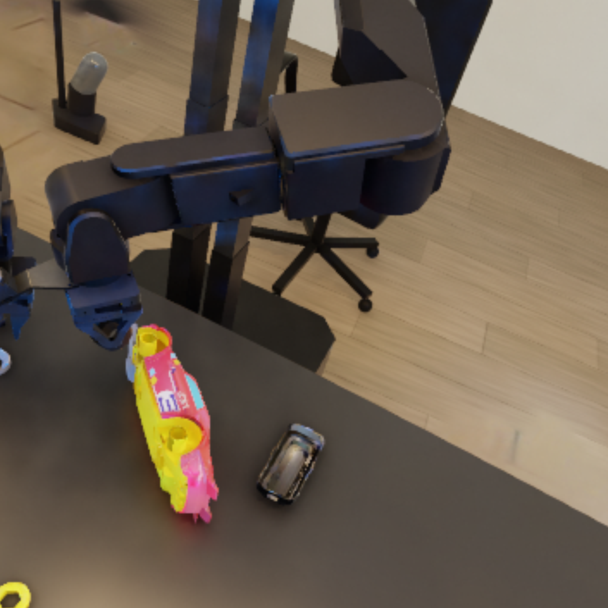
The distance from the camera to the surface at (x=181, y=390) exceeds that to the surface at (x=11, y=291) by 10 cm.
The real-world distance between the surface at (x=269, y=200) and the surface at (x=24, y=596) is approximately 46 cm.
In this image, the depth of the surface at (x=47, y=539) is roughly 69 cm.
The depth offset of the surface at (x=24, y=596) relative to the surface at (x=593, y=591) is -13 cm.
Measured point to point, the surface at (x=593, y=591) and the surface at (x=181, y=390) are 59 cm apart.
